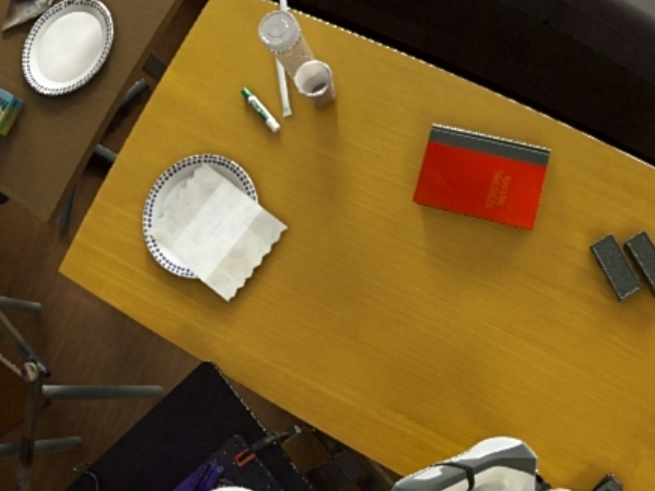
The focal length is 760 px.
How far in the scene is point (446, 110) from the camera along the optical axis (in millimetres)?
1510

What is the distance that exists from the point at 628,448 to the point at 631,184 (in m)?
0.51

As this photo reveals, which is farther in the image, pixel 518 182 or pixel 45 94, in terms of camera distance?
pixel 45 94

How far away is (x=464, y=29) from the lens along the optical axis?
2.31m

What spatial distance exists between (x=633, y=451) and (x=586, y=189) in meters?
0.51

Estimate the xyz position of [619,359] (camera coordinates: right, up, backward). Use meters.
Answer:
(0.548, -0.212, -1.343)

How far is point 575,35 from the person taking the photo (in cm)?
211.1

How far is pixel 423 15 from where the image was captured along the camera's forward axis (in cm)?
235.2

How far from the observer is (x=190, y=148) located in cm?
163.0

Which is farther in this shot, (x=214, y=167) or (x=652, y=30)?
(x=652, y=30)

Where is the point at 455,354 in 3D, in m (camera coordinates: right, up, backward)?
(0.243, -0.207, -1.419)

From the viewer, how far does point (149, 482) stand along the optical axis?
142.6 cm

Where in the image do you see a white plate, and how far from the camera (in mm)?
(170, 262), 1578 mm

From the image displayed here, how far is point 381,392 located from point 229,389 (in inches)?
11.47

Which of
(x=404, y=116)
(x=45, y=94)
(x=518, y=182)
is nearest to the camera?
(x=518, y=182)

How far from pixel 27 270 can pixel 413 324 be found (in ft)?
5.37

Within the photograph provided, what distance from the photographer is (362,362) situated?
1458 millimetres

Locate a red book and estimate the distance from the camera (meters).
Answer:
[497, 172], 1.412 meters

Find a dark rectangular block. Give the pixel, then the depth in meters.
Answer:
(622, 289), 1.338 meters

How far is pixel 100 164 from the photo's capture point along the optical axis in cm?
253.4

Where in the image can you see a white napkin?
(214, 223)
